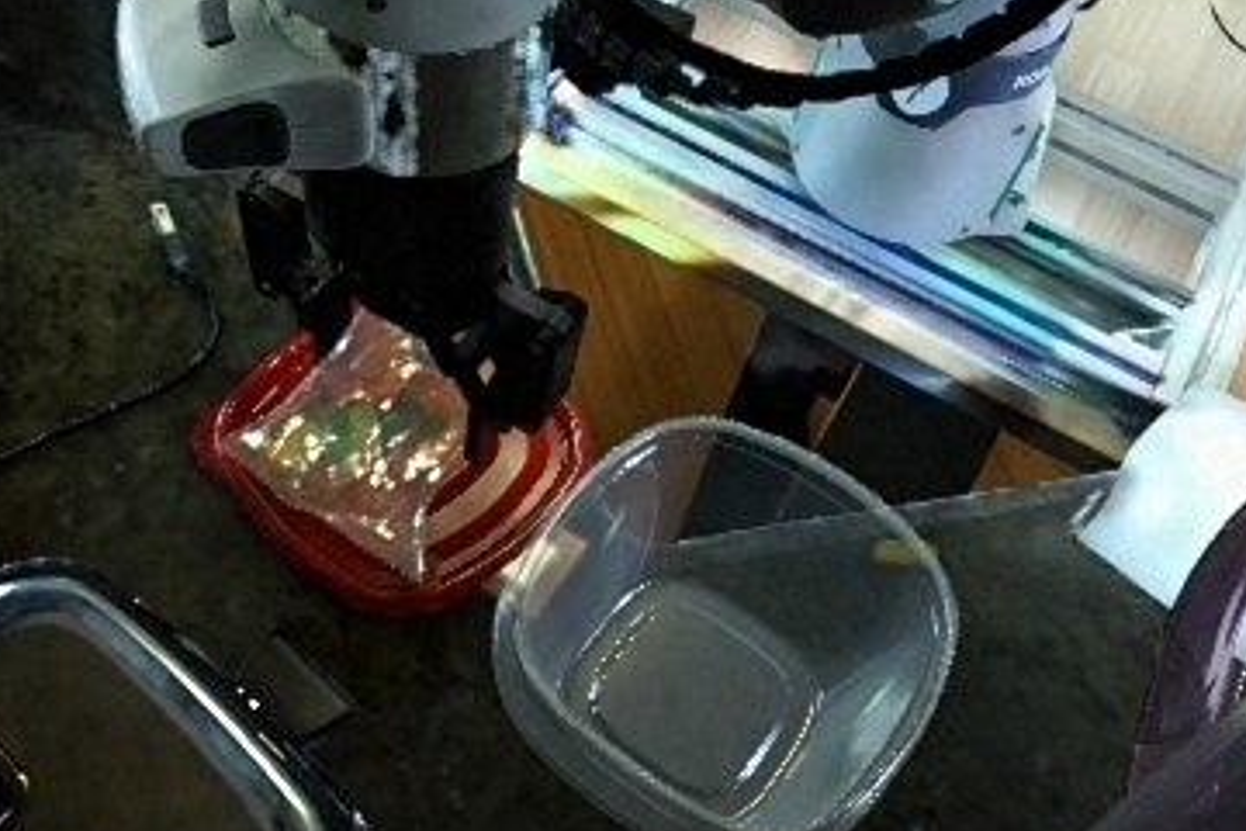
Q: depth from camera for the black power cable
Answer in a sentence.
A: In camera coordinates, the black power cable has a depth of 24.2 inches.
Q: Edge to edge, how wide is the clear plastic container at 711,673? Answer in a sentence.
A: From the image, the width of the clear plastic container at 711,673 is estimated at 6.1 inches.
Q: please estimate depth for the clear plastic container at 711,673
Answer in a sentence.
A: In this image, the depth of the clear plastic container at 711,673 is roughly 20.9 inches.
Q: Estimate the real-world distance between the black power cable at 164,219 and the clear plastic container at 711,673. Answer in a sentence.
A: The estimated distance from the clear plastic container at 711,673 to the black power cable at 164,219 is 14.0 inches.
